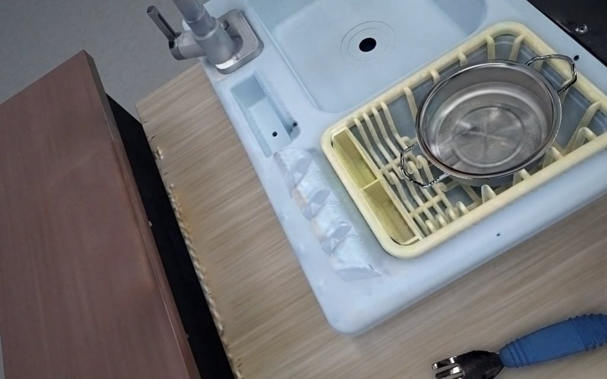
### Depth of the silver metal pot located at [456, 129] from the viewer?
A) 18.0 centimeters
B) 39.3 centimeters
B

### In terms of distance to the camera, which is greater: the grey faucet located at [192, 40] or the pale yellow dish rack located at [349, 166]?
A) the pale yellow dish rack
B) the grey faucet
B

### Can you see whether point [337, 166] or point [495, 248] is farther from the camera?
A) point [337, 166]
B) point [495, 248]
A

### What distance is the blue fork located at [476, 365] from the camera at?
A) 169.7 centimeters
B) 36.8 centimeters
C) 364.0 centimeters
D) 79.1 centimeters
B

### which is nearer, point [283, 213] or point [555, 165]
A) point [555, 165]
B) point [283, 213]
A

